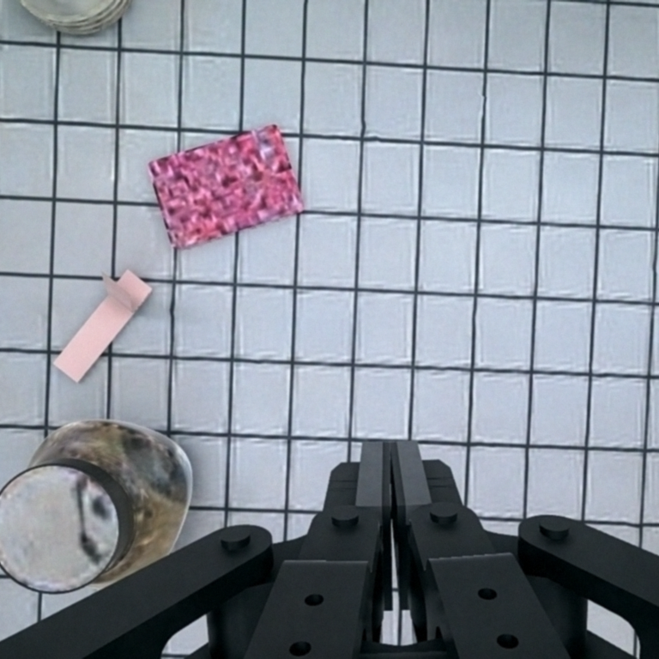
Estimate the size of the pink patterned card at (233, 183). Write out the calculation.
True size ~ 8.5 cm
Edges: (159, 206), (291, 166)
Size in pixels = sqrt((291 - 159)**2 + (206 - 166)**2) = 138 px
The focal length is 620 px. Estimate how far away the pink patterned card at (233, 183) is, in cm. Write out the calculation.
Distance from the camera = focal length * true size / size in pixels = 620 * 8.5 / 138 = 38.2 cm
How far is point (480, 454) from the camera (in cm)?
39.5
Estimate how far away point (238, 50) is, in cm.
38.6
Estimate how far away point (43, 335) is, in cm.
38.6
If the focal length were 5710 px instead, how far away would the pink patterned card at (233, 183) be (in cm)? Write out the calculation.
Distance from the camera = focal length * true size / size in pixels = 5710 * 8.5 / 138 = 351.7 cm
